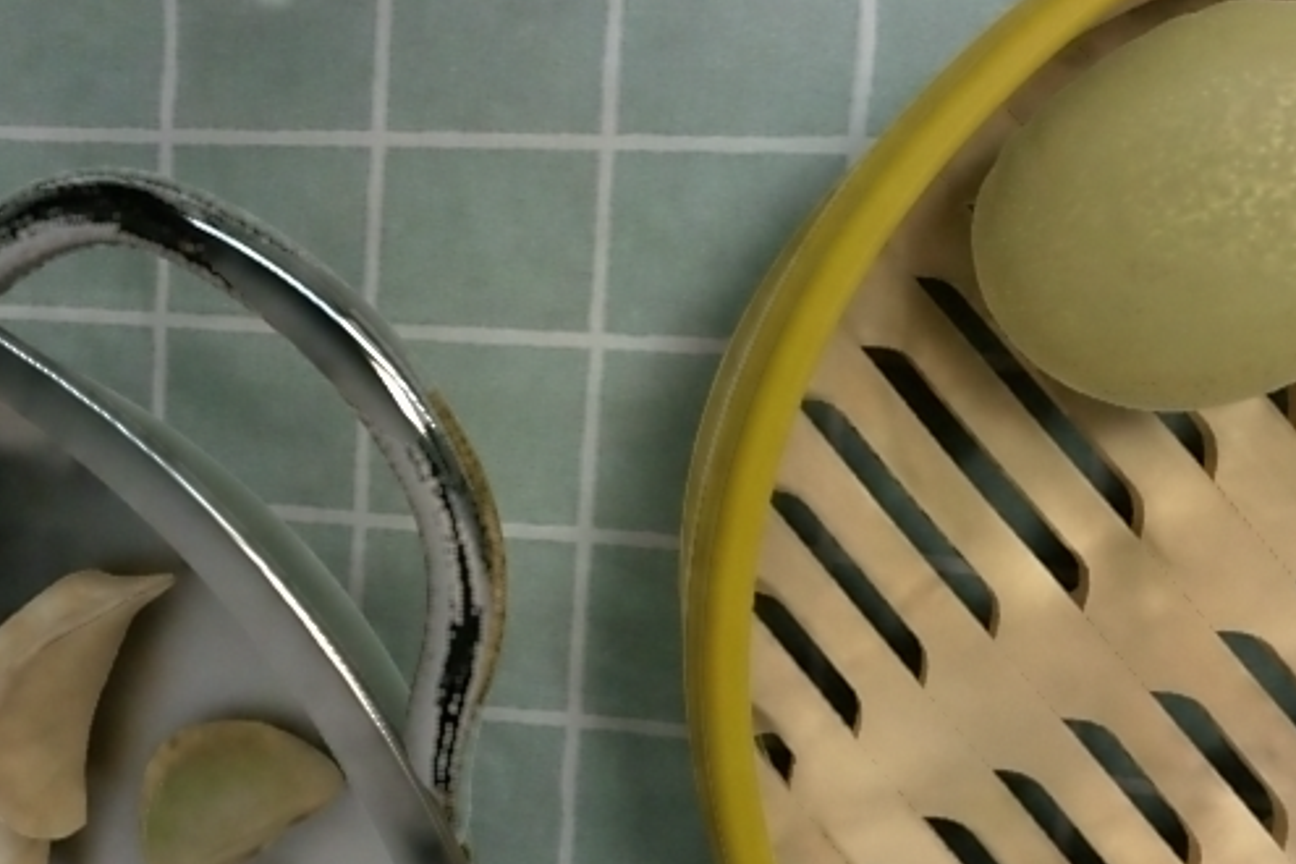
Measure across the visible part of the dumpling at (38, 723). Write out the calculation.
Physical span: about 4.9 cm
Opposite edges: (2, 821), (95, 571)
Apparent span = sqrt((95 - 2)^2 + (821 - 571)^2) = 267 px
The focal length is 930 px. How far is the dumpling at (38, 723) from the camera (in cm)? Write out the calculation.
Depth = focal length * physical span / apparent span = 930 * 4.9 / 267 = 17.1 cm
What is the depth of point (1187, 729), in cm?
17.4
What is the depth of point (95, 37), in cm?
20.3
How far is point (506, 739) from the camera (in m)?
0.196
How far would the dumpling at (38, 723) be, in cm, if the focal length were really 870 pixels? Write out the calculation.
Depth = focal length * physical span / apparent span = 870 * 4.9 / 267 = 16.0 cm
